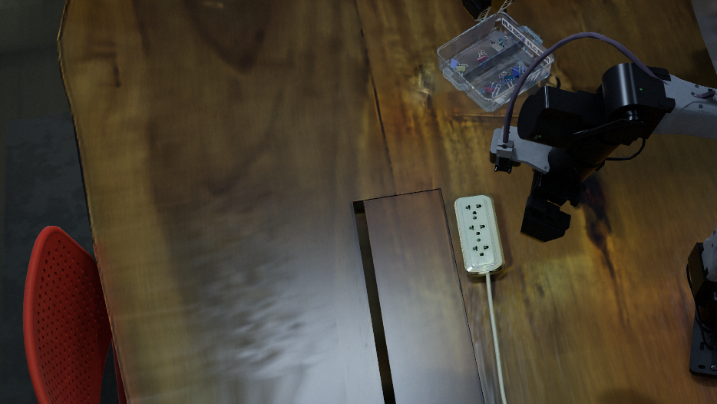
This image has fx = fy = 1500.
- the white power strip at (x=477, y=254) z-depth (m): 2.31
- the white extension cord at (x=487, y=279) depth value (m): 2.29
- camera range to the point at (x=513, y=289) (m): 2.29
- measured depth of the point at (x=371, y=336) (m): 2.26
